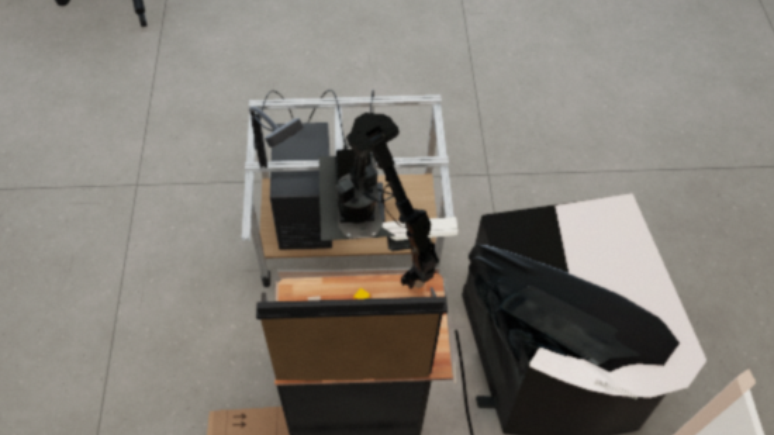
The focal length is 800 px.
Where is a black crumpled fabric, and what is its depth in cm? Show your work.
Location: (557, 317)
Opposite edges: (474, 291), (665, 363)
Apparent size = √((665 - 474)² + (363 - 291)²) = 204 px
Physical size ≈ 49.2 cm
Distance = focal length · physical size / apparent size = 800 · 49.2 / 204 = 192.9 cm
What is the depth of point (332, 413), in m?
1.978
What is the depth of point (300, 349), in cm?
164.2
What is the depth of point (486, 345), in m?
2.269
